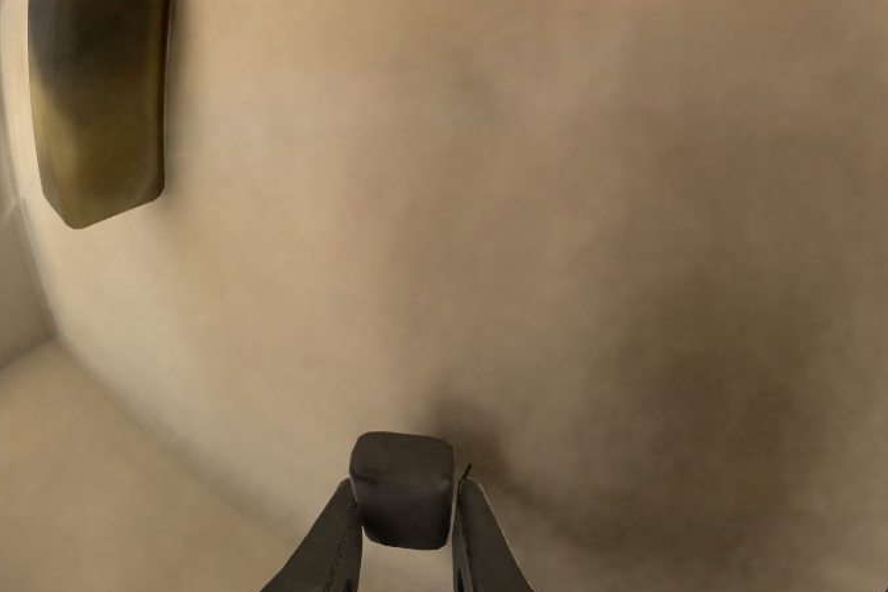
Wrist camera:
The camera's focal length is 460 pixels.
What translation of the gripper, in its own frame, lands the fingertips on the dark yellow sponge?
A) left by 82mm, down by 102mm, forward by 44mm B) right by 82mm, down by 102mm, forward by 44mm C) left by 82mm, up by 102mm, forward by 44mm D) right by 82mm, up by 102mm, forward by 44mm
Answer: C
